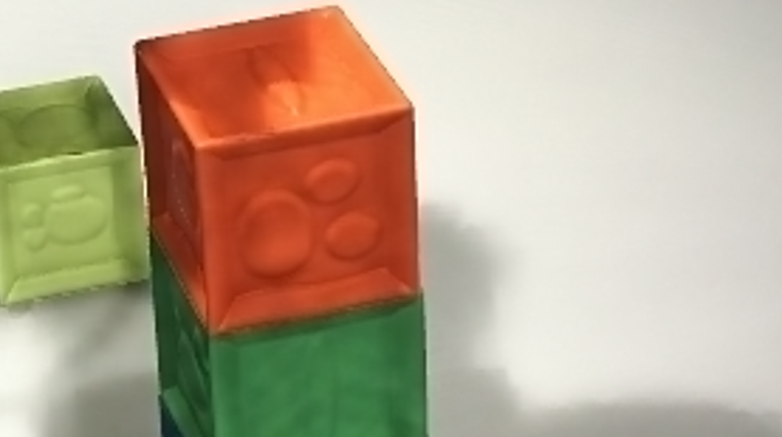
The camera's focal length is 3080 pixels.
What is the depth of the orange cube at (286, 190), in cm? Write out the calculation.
Physical span: about 7.4 cm
Endpoints: (255, 19), (309, 317)
Span in the image = sqrt((309 - 255)^2 + (317 - 19)^2) = 303 px
Distance from the camera = focal length * physical span / span in the image = 3080 * 7.4 / 303 = 75.2 cm
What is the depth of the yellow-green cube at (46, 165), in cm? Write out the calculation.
Physical span: about 7.5 cm
Endpoints: (33, 84), (68, 292)
Span in the image = sqrt((68 - 33)^2 + (292 - 84)^2) = 211 px
Distance from the camera = focal length * physical span / span in the image = 3080 * 7.5 / 211 = 109.5 cm
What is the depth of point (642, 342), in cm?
99.3
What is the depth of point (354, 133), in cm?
71.2
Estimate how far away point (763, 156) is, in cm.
108.7
